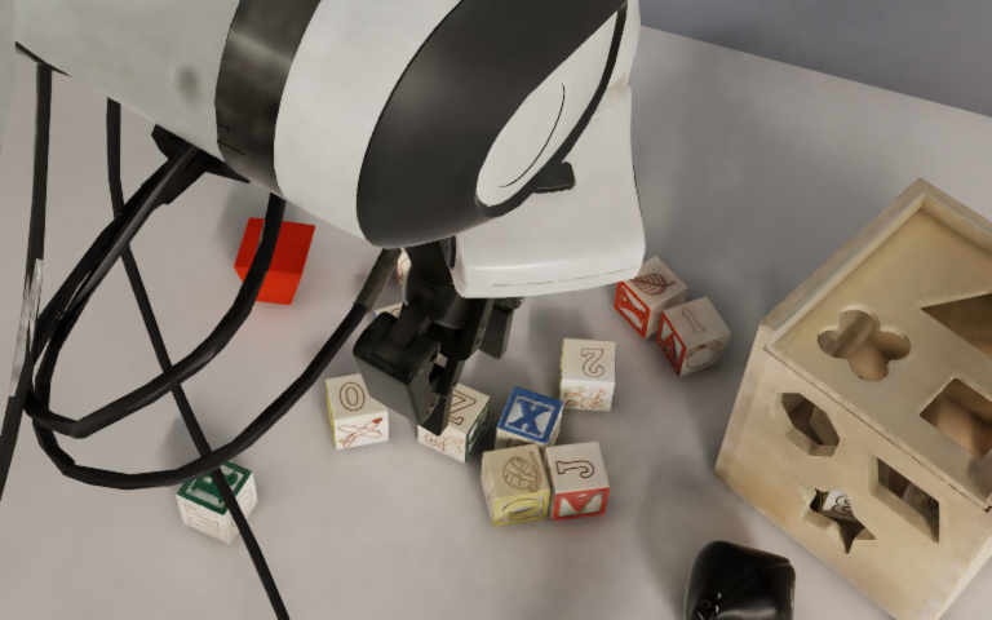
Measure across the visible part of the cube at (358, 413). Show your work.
Real size ~ 4.1 cm
Edges: (351, 374), (364, 445)
Size in the image = sqrt((364 - 351)**2 + (445 - 374)**2) = 72 px
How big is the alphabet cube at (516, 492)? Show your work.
Real size ~ 4.3 cm
Edges: (509, 446), (521, 523)
Size in the image = sqrt((521 - 509)**2 + (523 - 446)**2) = 78 px
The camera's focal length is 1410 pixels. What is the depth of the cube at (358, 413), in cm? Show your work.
Depth = focal length * real size / size in the image = 1410 * 4.1 / 72 = 80.3 cm
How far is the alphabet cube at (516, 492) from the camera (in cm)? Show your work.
Depth = focal length * real size / size in the image = 1410 * 4.3 / 78 = 77.7 cm
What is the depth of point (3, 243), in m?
0.873
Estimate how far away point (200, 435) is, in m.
0.636
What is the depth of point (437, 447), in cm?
79.0
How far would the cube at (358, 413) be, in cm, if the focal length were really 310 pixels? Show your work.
Depth = focal length * real size / size in the image = 310 * 4.1 / 72 = 17.7 cm
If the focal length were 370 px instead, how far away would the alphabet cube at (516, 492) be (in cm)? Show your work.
Depth = focal length * real size / size in the image = 370 * 4.3 / 78 = 20.4 cm
